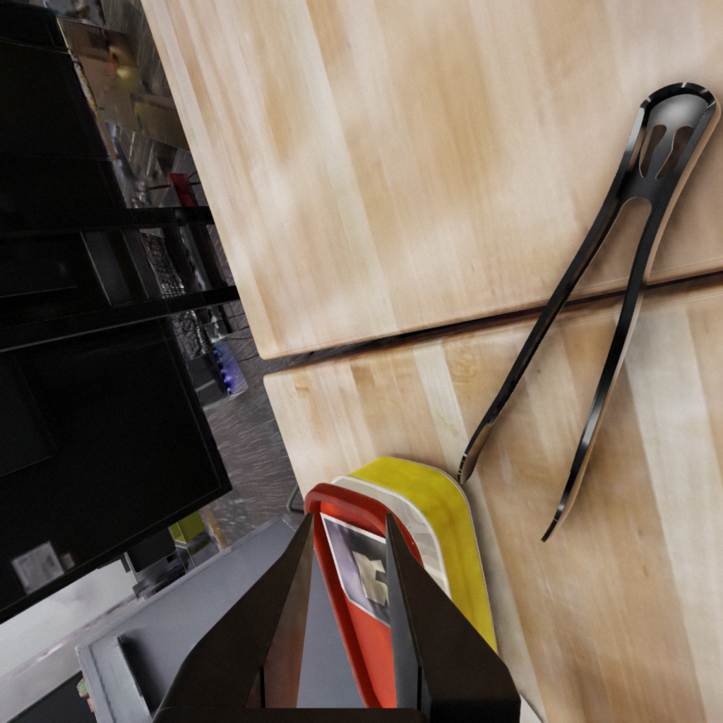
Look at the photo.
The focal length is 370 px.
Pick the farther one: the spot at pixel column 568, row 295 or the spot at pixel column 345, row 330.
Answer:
spot at pixel column 345, row 330
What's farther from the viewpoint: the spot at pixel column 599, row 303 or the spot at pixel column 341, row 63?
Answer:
spot at pixel column 341, row 63
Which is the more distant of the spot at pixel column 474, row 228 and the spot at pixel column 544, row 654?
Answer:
spot at pixel column 544, row 654
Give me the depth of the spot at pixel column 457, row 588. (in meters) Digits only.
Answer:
0.256
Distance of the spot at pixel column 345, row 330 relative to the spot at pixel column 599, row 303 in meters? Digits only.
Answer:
0.191
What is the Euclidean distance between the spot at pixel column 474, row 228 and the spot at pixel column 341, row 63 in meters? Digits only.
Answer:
0.149
